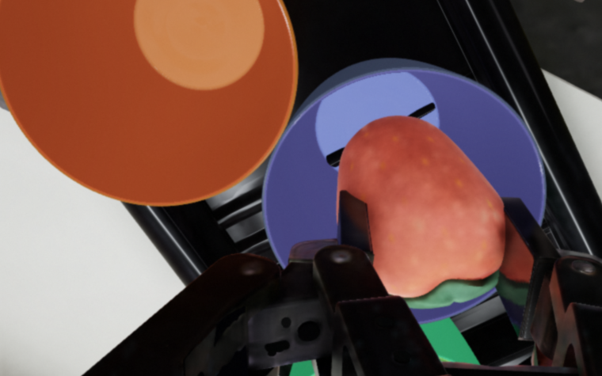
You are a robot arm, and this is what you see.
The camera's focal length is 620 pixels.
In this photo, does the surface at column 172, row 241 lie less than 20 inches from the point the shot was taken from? yes
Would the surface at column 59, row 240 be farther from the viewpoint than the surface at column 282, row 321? yes
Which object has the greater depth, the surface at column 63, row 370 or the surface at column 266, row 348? the surface at column 63, row 370
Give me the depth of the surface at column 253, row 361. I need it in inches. 4.9 inches
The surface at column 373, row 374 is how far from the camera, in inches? 3.5 inches
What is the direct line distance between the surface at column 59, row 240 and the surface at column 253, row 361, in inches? 6.9 inches
